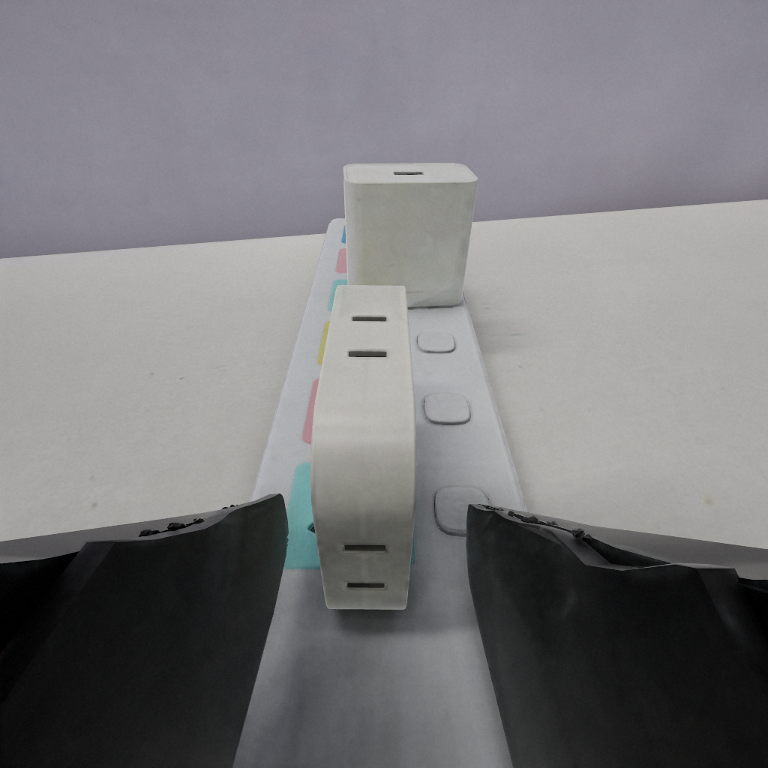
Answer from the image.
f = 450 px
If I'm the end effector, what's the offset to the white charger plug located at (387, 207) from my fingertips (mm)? Approximately 3 mm to the right, 33 mm up and 127 mm forward.
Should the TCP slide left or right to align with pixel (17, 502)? I'd say left.
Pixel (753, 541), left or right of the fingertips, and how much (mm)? Maybe 127 mm to the right.
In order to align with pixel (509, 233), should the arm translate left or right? For pixel (509, 233), it's right.
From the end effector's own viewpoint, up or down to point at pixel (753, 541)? Down, in the image.
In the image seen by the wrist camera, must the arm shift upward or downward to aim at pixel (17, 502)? Should be down.
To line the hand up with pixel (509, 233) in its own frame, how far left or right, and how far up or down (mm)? In the gripper's frame, pointing the fingers straight at pixel (509, 233) calls for a shift of 107 mm to the right and 20 mm down.
